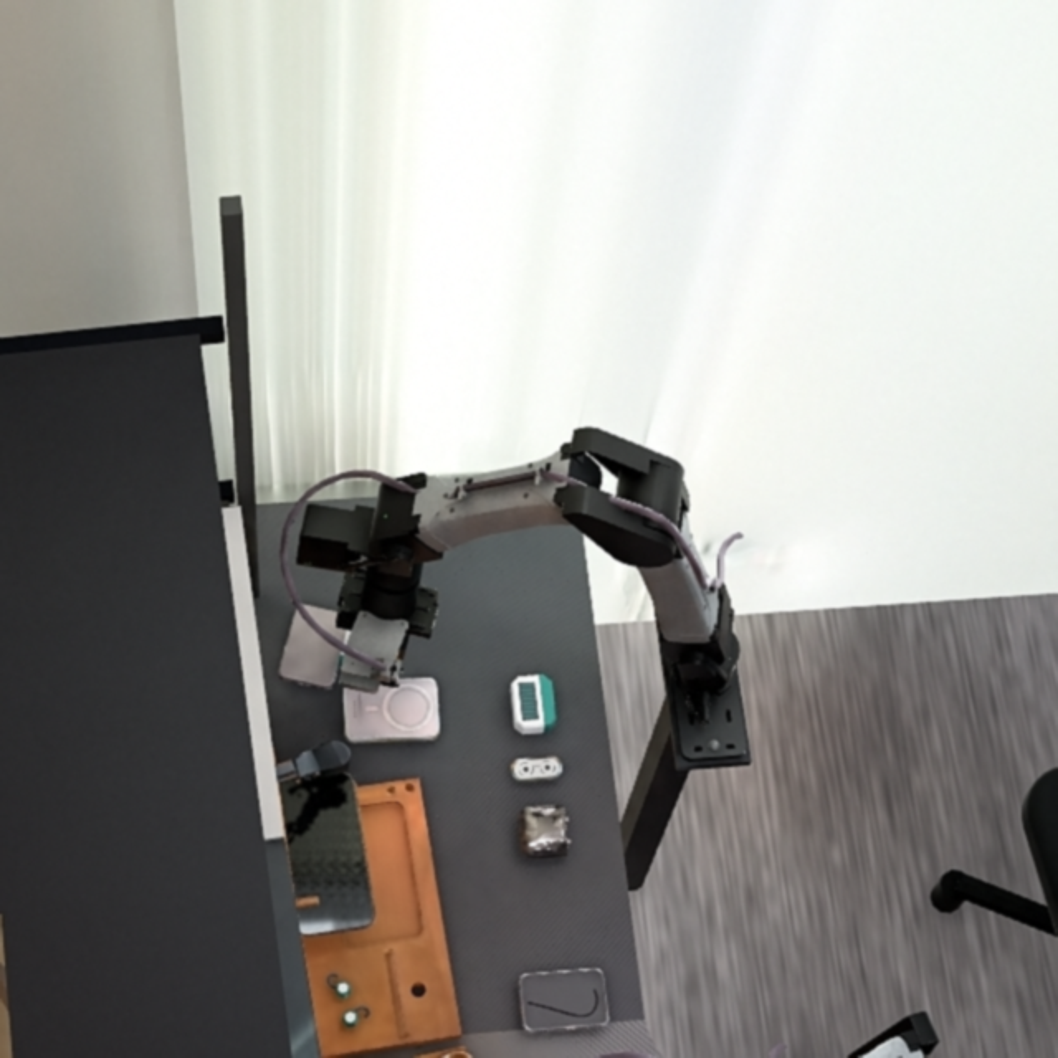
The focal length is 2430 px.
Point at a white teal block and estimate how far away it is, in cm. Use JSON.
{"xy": [538, 695], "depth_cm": 257.9}
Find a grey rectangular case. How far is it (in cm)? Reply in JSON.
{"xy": [572, 1005], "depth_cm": 245.1}
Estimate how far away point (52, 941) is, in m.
1.87
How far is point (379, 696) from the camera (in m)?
2.57
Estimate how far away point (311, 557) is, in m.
2.42
